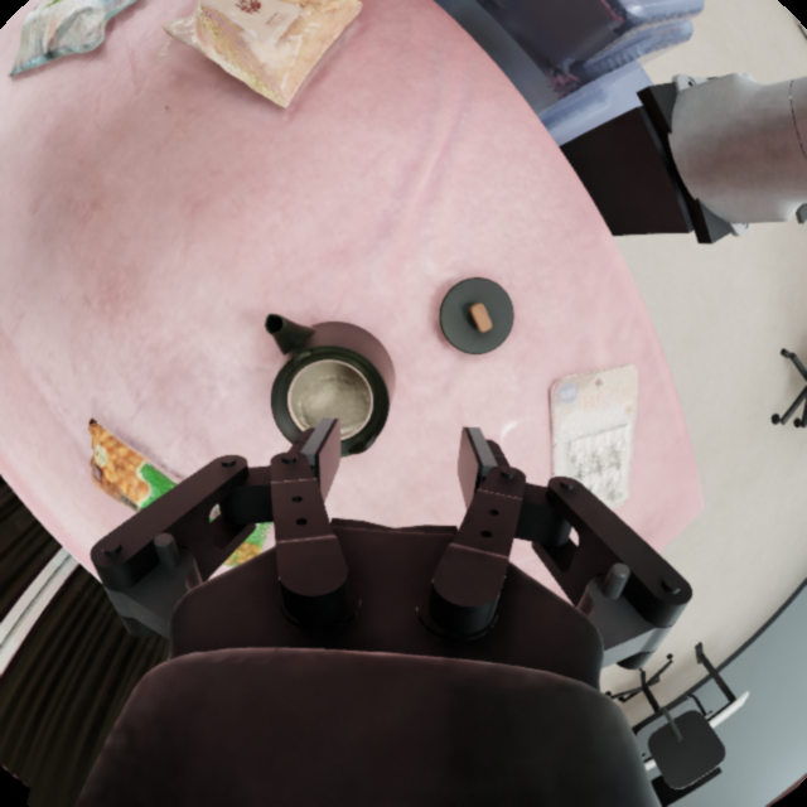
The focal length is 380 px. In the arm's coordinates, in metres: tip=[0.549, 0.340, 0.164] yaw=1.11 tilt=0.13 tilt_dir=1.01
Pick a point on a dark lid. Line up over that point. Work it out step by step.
Dark lid: at (463, 309)
Going straight down, the gripper lands at: (385, 379)
Error right in the picture ≈ 0.059 m
Error up in the picture ≈ 0.045 m
Picture right, in the arm's axes = (cos(yaw), sin(yaw)) = (cos(1.11), sin(1.11)) = (0.445, 0.896)
Picture up, in the arm's axes = (-sin(yaw), cos(yaw)) = (-0.896, 0.445)
Move = error right · picture right + error up · picture up = 0.059 · (0.445, 0.896) + 0.045 · (-0.896, 0.445) = (-0.014, 0.073) m
New position = tip + move = (0.549, 0.340) + (-0.014, 0.073) = (0.535, 0.413) m
Distance to move = √((-0.014)² + 0.073²) = 0.074 m
Lined up before the move (within 0.02 m)? 0.074 ≥ 0.02, so no
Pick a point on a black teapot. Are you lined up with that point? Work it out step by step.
Black teapot: at (308, 386)
Going straight down, the gripper lands at: (385, 379)
Error right in the picture ≈ -0.059 m
Error up in the picture ≈ -0.021 m
Picture right, in the arm's axes = (cos(yaw), sin(yaw)) = (cos(1.11), sin(1.11)) = (0.445, 0.896)
Picture up, in the arm's axes = (-sin(yaw), cos(yaw)) = (-0.896, 0.445)
Move = error right · picture right + error up · picture up = -0.059 · (0.445, 0.896) + (-0.021) · (-0.896, 0.445) = (-0.007, -0.062) m
New position = tip + move = (0.549, 0.340) + (-0.007, -0.062) = (0.542, 0.278) m
Distance to move = √((-0.007)² + (-0.062)²) = 0.062 m
Lined up (within 0.02 m)? 0.062 ≥ 0.02, so no
